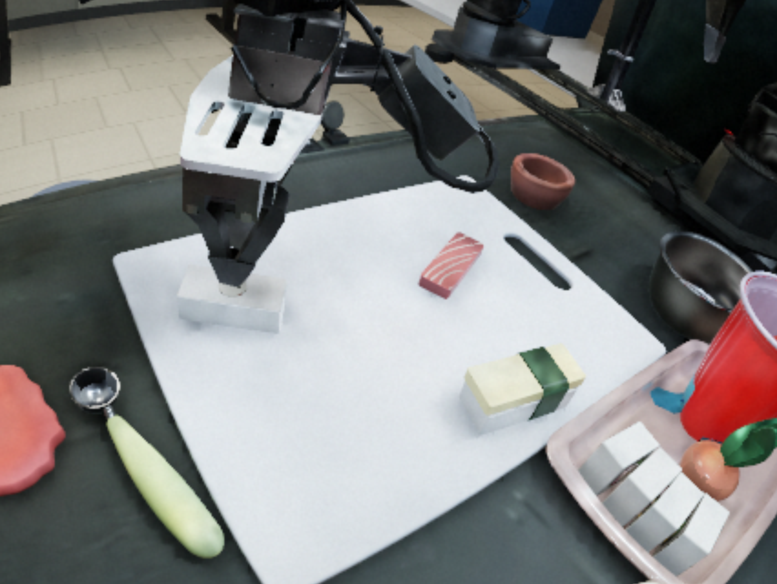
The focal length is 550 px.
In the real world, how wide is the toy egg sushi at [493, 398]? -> 4.3cm
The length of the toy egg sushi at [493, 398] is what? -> 7.9cm
